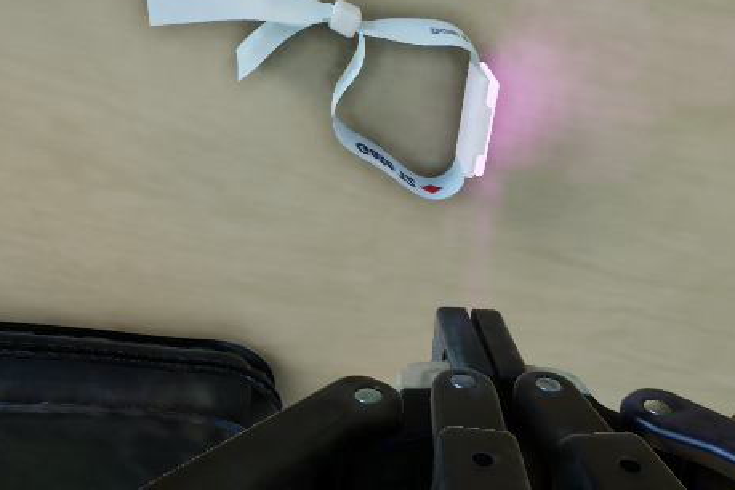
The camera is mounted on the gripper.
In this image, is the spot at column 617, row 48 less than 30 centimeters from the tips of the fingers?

Yep

